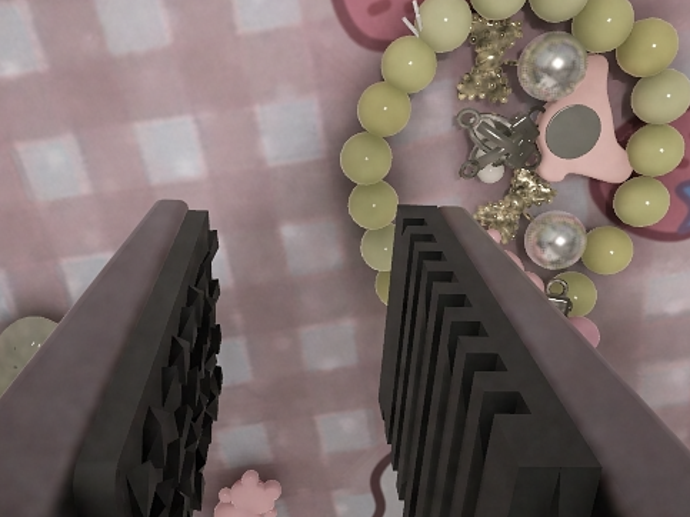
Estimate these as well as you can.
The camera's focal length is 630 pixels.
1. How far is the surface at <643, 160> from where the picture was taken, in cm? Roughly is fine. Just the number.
12
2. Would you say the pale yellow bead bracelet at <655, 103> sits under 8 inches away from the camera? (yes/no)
yes
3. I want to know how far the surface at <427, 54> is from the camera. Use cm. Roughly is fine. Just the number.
11
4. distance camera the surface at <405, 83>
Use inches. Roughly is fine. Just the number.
4
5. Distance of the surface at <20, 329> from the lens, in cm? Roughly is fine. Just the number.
13
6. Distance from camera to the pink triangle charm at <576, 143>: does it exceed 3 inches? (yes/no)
yes
